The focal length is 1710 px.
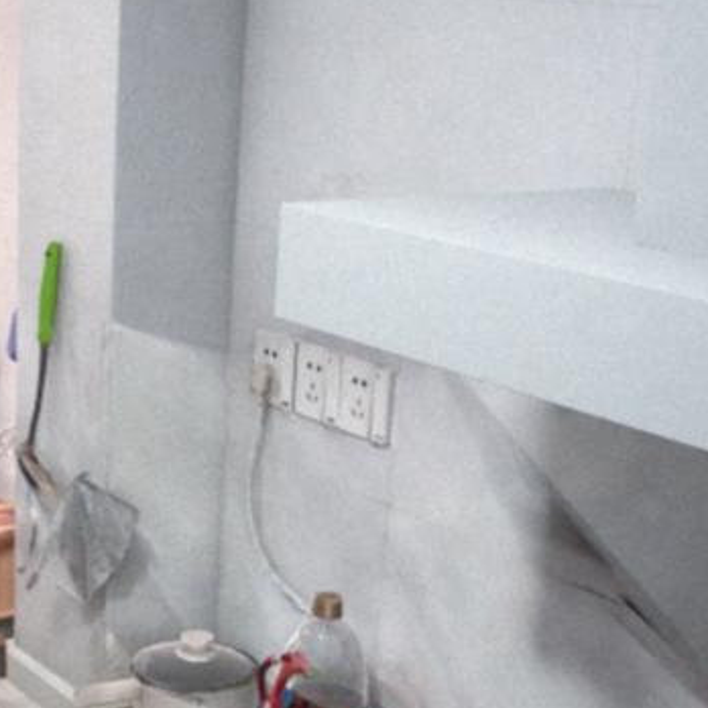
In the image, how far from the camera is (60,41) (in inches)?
86.00

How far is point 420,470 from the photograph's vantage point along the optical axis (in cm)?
201.7

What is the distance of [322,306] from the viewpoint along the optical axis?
4.815 feet

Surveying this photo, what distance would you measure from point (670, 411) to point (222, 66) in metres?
1.137

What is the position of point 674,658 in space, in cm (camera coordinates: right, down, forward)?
(32.3, 30.7, 175.0)

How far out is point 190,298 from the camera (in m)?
2.227

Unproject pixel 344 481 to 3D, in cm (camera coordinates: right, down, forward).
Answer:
(-1.1, 15.7, 212.4)

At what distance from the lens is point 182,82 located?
2151mm

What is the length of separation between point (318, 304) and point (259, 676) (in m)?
0.741

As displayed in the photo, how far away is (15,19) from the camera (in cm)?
268.4

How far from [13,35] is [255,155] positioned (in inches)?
26.84

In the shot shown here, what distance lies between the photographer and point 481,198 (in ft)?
5.298

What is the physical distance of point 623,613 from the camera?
179.7cm

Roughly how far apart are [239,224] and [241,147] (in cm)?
9.9

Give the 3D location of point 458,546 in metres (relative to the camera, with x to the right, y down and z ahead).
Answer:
(0.120, 0.221, 1.978)

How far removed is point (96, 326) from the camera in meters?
2.181
